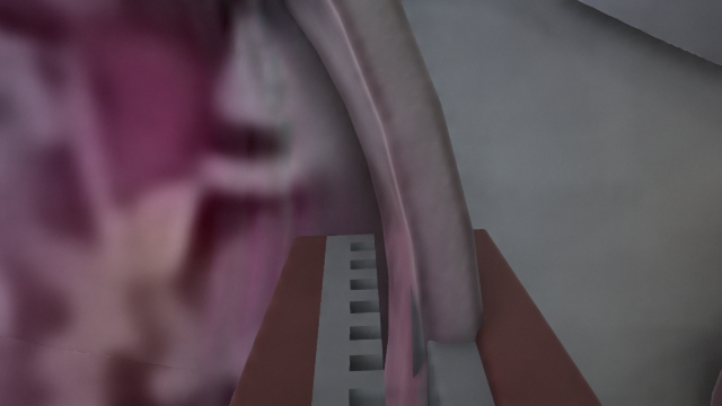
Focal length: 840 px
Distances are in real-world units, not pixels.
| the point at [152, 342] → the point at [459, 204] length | 5.5 cm. |
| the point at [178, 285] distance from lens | 9.9 cm. |
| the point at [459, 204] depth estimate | 5.4 cm. |
